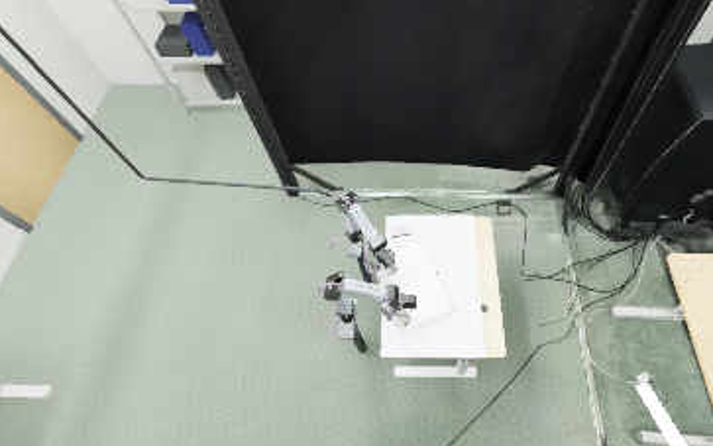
The estimated depth of the spot at (482, 81) from the camera is 7.6 feet.
Between the spot at (611, 329) and the spot at (458, 297), the more distant from the lens is the spot at (611, 329).
From the viewpoint of this photo, the spot at (315, 331) is 8.6 feet away.
The 3D distance between the white board at (458, 258) and the spot at (329, 173) comes to 5.1 feet.
From the viewpoint of this photo, the white board at (458, 258) is 6.9 feet away.
The spot at (611, 329) and the spot at (411, 59) are 6.7 feet apart.
